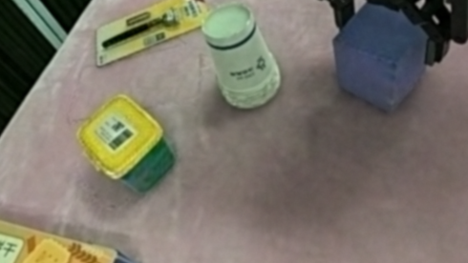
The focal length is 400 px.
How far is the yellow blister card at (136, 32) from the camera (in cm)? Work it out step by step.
Physical size ≈ 18.8 cm
Opposite edges: (95, 50), (205, 3)
Size in pixels = √((205 − 95)² + (50 − 3)²) = 120 px
Depth = focal length × physical size / size in pixels = 400 × 18.8 / 120 = 62.7 cm
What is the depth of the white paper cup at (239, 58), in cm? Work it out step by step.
Physical size ≈ 10.5 cm
Opposite edges: (214, 7), (256, 91)
Size in pixels = √((256 − 214)² + (91 − 7)²) = 94 px
Depth = focal length × physical size / size in pixels = 400 × 10.5 / 94 = 44.7 cm
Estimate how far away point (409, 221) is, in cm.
34.9
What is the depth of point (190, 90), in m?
0.523
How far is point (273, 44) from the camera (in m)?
0.531
